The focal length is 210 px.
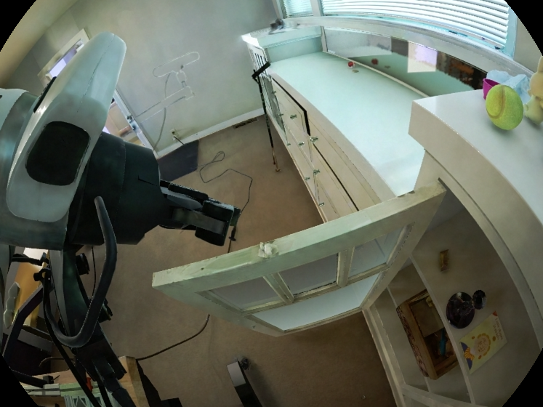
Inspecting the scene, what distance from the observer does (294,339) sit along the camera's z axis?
96.8cm

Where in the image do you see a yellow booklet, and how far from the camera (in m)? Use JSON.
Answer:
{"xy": [467, 341], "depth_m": 0.272}

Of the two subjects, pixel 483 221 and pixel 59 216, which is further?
pixel 483 221

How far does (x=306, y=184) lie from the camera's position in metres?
1.62

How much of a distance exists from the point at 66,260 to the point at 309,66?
1.30 metres

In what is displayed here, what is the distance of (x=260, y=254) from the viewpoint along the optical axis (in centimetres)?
27.4

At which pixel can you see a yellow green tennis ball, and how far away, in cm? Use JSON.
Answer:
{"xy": [496, 119], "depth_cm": 15.3}

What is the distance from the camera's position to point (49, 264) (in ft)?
0.88

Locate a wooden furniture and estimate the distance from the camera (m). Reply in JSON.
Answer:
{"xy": [344, 209], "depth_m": 0.826}

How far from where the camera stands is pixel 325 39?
113.1 centimetres

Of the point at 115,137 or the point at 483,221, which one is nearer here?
the point at 115,137

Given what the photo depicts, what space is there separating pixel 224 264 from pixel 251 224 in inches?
49.54

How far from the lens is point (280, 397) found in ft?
2.52

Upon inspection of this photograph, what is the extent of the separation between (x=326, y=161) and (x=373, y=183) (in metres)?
0.45

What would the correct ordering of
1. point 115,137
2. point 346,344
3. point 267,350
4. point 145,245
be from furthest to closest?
point 145,245, point 267,350, point 346,344, point 115,137

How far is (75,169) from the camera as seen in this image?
55 millimetres

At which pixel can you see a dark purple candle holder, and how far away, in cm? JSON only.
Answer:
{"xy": [462, 306], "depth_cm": 31.3}

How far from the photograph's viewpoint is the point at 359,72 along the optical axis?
0.85m

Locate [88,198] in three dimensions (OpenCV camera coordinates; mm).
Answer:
(-92, -3, 79)

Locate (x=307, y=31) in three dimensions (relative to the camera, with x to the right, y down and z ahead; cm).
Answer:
(24.6, -117.6, 111.3)

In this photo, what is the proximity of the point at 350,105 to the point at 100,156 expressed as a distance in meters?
0.75
